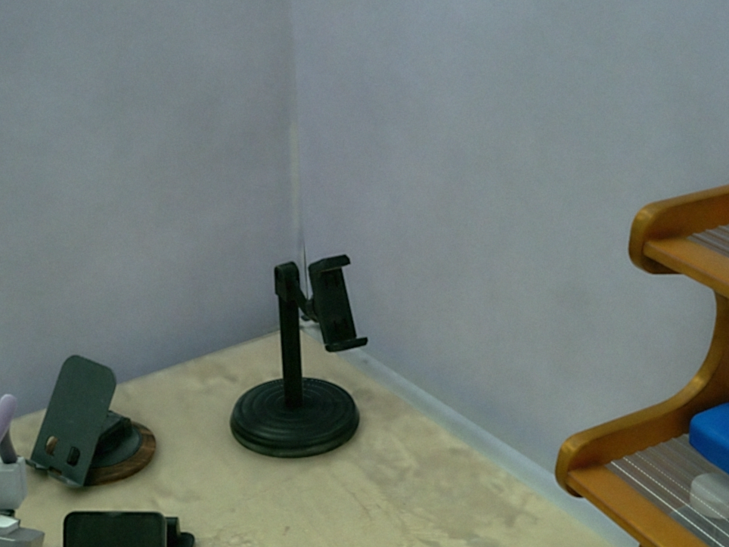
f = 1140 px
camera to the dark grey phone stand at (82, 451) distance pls 91.3 cm
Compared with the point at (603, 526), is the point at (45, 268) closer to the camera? No
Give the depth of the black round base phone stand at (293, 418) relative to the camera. 97.4 cm
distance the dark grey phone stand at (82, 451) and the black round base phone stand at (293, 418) 17.9 cm
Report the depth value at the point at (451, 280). 99.7 cm
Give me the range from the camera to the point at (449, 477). 92.7 cm
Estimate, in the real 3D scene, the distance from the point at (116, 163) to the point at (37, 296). 14.2 cm
